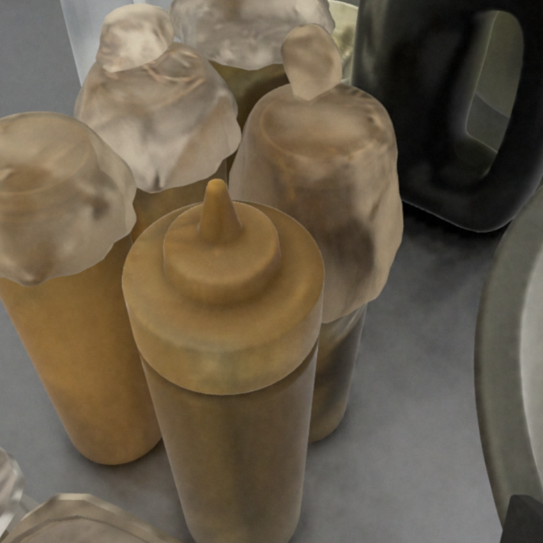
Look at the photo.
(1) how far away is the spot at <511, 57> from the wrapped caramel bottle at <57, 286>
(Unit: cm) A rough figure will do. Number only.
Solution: 39
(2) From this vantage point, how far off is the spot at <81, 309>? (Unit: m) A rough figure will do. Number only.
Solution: 0.22
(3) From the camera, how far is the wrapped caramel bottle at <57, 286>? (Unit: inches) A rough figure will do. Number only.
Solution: 8
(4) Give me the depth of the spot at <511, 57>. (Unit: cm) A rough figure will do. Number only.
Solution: 46
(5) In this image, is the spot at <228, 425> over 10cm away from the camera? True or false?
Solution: true
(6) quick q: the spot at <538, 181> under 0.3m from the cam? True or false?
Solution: false
